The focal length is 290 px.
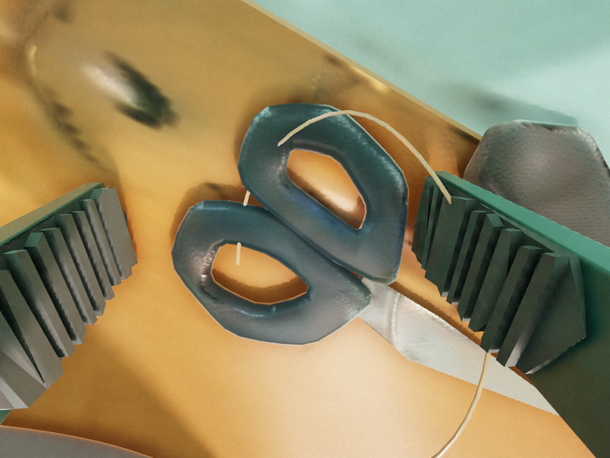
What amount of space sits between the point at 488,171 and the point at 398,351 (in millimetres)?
59

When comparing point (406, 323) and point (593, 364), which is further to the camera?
point (406, 323)

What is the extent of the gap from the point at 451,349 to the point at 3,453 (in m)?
0.131

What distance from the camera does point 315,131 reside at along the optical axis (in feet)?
0.250

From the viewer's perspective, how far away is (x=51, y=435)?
0.280 ft

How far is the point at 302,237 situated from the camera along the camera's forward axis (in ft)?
0.265

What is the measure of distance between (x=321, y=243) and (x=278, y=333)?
0.095 ft

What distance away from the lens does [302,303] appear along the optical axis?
0.084 metres

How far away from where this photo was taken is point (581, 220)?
3.24 inches

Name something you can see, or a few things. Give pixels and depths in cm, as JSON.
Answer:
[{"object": "black handled scissors", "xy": [282, 235], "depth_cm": 7.9}]

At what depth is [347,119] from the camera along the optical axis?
0.077 metres

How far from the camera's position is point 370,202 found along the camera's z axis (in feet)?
0.268

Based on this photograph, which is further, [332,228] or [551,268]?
[332,228]

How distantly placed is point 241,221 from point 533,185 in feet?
0.255

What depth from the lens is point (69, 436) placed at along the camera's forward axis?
0.287ft

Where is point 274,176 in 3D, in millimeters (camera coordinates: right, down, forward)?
(-8, -14, 76)

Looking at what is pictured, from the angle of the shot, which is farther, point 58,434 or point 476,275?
point 58,434

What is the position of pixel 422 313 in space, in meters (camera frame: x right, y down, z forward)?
(0.035, 0.026, 0.091)
